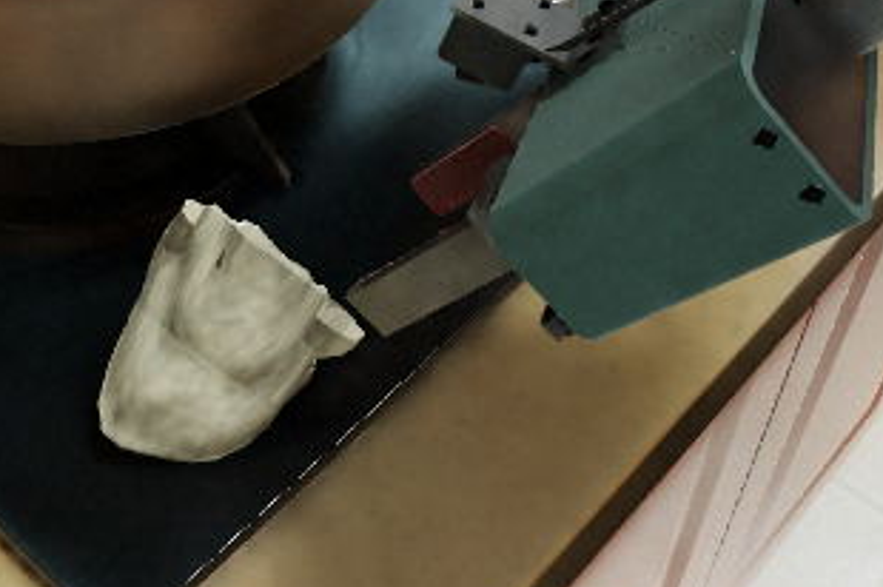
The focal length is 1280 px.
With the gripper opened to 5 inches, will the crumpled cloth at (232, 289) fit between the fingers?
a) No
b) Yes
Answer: b)
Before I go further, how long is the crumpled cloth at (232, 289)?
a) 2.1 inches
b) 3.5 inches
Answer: b)
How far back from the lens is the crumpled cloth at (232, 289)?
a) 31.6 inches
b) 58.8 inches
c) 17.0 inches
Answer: c)
